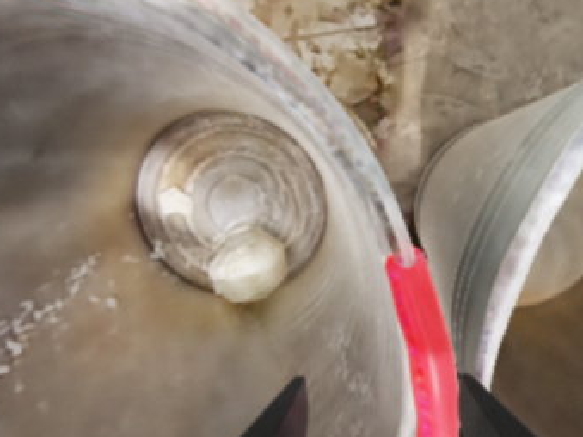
> What's the spatial distance between point column 380, row 62 and point column 451, row 252? Use cm. Digits only.
26.1
> closer to camera: point column 18, row 11 or point column 539, row 408?
point column 18, row 11
> Roughly how far is point column 539, row 408 from point column 243, row 171 in the actual scene? Use cm. Digits only.
38.6
> In this picture, how far from the camera is point column 578, row 406? Use cm. Digits only.
28.1
> Next: point column 451, row 252 or point column 380, row 62, which is closer to the camera?
point column 451, row 252
